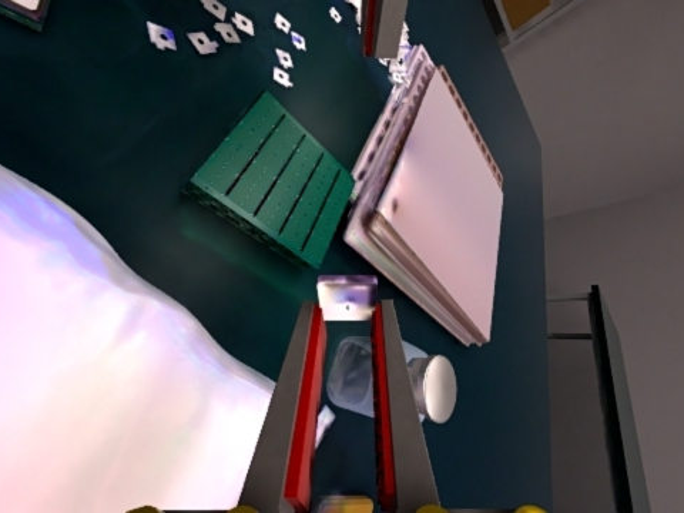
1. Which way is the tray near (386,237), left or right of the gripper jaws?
right
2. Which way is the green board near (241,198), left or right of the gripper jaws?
left
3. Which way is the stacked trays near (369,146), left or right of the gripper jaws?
right
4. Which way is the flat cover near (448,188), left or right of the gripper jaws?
right
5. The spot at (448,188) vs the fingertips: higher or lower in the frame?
higher
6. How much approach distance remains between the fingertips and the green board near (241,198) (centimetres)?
12.4
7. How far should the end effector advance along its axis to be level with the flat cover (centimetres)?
34.2
